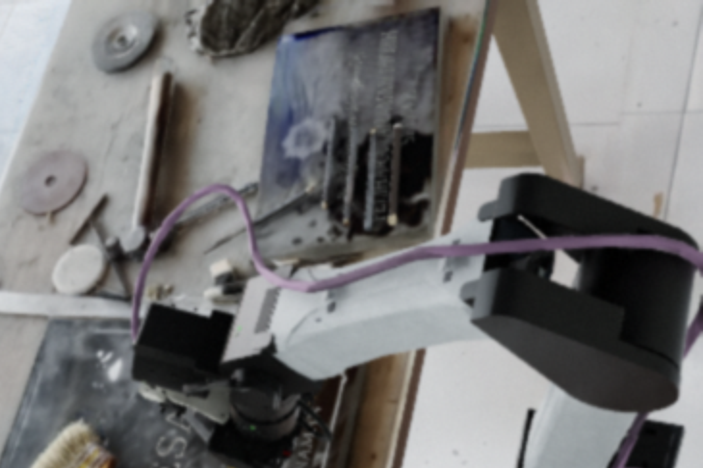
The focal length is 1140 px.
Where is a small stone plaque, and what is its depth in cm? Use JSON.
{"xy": [374, 62], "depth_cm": 131.5}
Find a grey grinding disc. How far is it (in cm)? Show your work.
Position in the image: (106, 51)
Edge pixels: (96, 69), (150, 15)
Size in pixels = sqrt((150 - 96)^2 + (69 - 15)^2) = 76 px
True size ≈ 10.3 cm
Distance from the camera = focal length * true size / size in pixels = 1140 * 10.3 / 76 = 154.5 cm
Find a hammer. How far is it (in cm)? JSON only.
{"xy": [145, 203], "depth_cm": 136.0}
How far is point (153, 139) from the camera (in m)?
1.41
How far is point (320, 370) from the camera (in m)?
0.76
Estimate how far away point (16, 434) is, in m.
1.28
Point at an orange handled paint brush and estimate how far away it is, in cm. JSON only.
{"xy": [81, 465], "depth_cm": 119.7}
